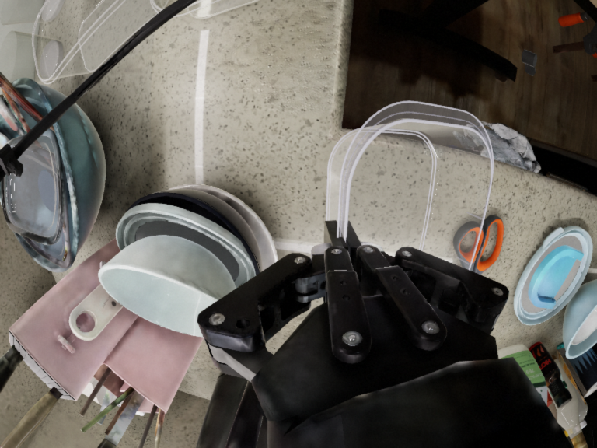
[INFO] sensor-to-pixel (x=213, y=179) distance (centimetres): 28.3
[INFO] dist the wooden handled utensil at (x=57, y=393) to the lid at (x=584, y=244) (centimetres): 75.3
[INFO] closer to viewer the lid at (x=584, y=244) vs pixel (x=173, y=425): lid at (x=584, y=244)
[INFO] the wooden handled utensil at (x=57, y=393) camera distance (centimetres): 15.0
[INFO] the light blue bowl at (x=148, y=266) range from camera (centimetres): 16.7
